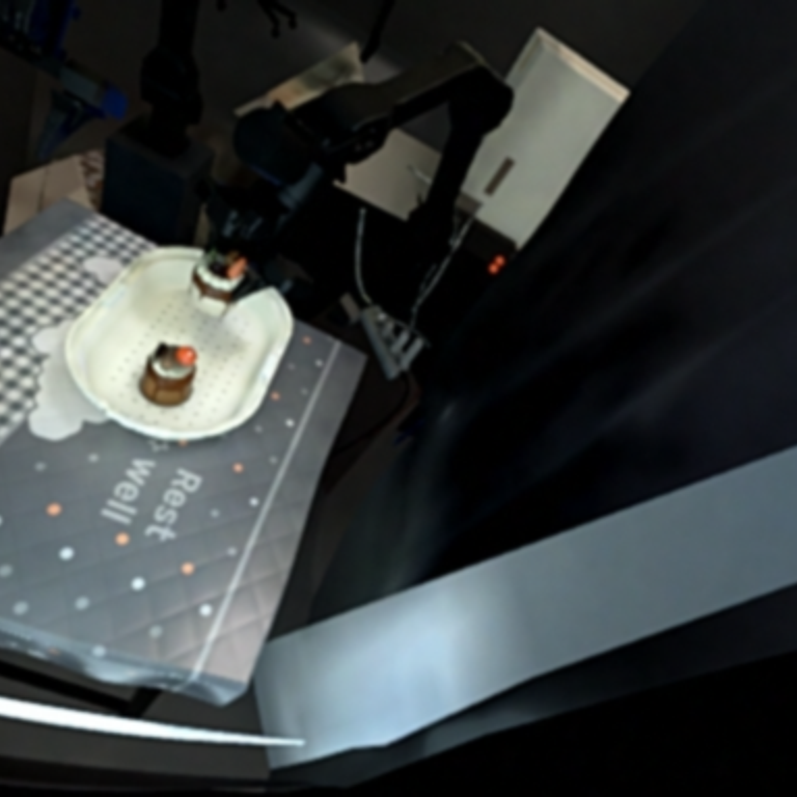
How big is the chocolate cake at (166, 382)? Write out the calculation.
True size ≈ 7.5 cm
Endpoints: (162, 406), (173, 344)
Apparent size = √((173 − 162)² + (406 − 344)²) = 63 px
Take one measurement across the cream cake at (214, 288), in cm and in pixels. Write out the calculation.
True size ≈ 7.6 cm
Endpoints: (209, 315), (221, 255)
Apparent size = √((221 − 209)² + (315 − 255)²) = 61 px
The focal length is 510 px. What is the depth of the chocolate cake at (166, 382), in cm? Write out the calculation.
Depth = focal length × true size / apparent size = 510 × 7.5 / 63 = 60.7 cm
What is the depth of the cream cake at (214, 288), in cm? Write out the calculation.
Depth = focal length × true size / apparent size = 510 × 7.6 / 61 = 63.5 cm
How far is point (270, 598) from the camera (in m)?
0.530
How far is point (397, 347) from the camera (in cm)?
127.7
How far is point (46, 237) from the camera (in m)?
0.673
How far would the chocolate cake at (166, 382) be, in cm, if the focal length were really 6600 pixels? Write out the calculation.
Depth = focal length × true size / apparent size = 6600 × 7.5 / 63 = 785.7 cm
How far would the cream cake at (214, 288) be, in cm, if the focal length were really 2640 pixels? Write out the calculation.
Depth = focal length × true size / apparent size = 2640 × 7.6 / 61 = 328.9 cm
